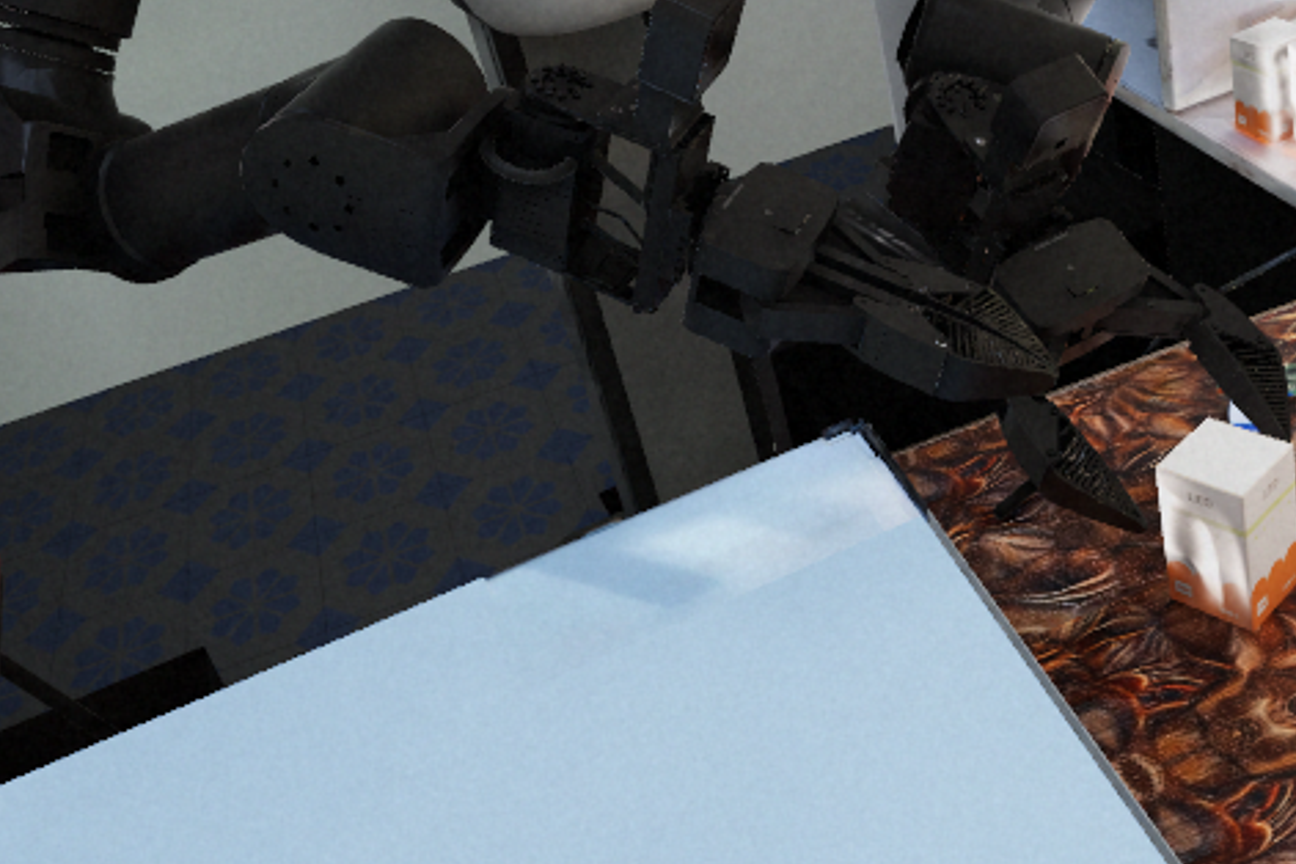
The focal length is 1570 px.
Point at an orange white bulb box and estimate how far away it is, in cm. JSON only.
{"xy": [1269, 70], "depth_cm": 130.2}
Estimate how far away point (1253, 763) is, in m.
0.730
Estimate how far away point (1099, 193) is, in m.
1.973
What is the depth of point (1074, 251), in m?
0.847
